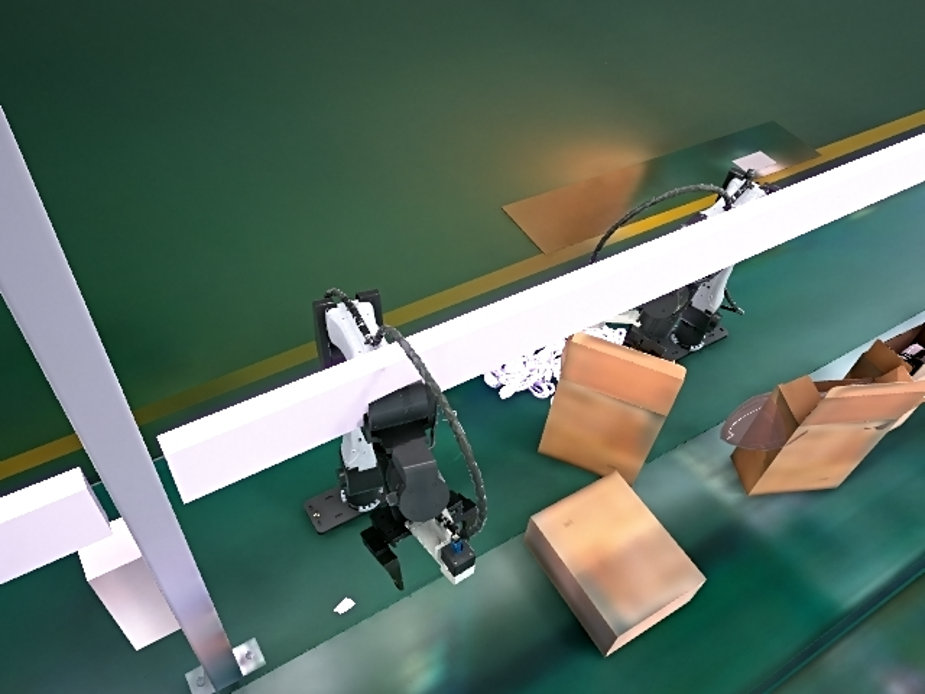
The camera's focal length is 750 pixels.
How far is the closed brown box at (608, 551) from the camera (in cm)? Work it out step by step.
Physical span ≈ 24.2 cm
Edges: (569, 495), (657, 621)
Span in pixels = √((657 - 569)² + (621 - 495)²) = 154 px
Depth = focal length · physical span / span in pixels = 750 · 24.2 / 154 = 117.9 cm
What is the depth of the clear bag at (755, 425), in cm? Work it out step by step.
Physical span ≈ 9.8 cm
Edges: (738, 407), (776, 447)
Span in pixels = √((776 - 738)² + (447 - 407)²) = 55 px
Depth = focal length · physical span / span in pixels = 750 · 9.8 / 55 = 133.6 cm
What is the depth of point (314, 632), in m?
1.188
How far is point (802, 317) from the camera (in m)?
1.756
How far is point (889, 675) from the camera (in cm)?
122.0
